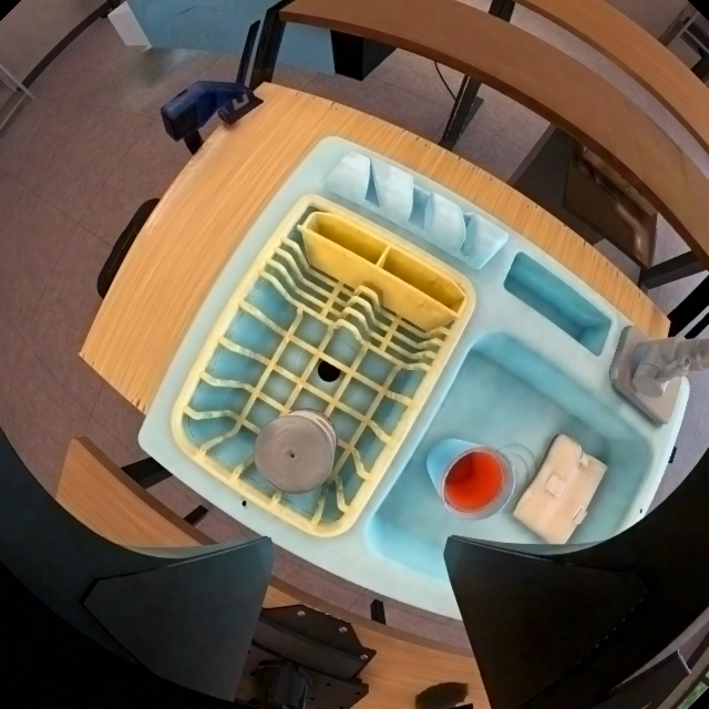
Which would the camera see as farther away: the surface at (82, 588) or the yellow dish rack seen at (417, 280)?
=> the yellow dish rack seen at (417, 280)
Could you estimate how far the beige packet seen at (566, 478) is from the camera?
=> 23.0 cm
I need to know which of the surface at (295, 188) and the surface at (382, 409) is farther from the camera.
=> the surface at (382, 409)
